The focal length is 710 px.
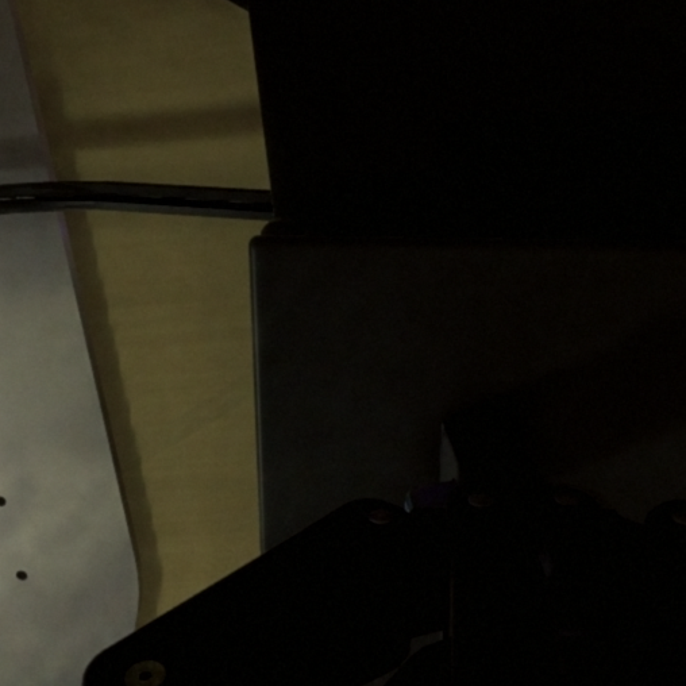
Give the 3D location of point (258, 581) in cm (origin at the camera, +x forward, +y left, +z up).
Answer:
(10.1, 1.2, -3.4)

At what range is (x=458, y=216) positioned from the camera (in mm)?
184

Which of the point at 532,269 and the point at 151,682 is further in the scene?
the point at 532,269

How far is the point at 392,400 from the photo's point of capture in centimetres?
16.7

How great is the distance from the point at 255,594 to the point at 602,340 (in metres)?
0.101

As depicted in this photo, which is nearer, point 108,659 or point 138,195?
point 108,659

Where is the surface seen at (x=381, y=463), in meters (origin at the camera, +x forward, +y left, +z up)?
(0.172, -0.009, -0.029)

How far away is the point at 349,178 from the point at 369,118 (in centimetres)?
1.5

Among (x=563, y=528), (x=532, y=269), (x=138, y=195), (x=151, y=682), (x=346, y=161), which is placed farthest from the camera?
(x=138, y=195)

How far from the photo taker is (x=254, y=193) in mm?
227

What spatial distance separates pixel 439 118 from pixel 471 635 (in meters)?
0.129

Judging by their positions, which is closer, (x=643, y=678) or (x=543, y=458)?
(x=643, y=678)

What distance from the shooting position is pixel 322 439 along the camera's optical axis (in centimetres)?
17.1

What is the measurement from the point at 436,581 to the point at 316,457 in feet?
0.198

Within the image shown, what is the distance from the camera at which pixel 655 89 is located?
174 millimetres

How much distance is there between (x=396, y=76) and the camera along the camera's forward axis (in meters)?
0.174

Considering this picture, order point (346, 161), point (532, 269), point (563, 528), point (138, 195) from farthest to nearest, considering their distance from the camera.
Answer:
point (138, 195)
point (346, 161)
point (532, 269)
point (563, 528)

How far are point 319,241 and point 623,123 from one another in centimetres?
8.2

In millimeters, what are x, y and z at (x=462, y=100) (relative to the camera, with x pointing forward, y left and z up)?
(175, -29, 58)

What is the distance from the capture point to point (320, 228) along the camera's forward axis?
6.75 inches

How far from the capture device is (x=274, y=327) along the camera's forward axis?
0.530ft

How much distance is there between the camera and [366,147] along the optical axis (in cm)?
17.9

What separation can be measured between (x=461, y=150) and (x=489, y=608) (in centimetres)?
12.2
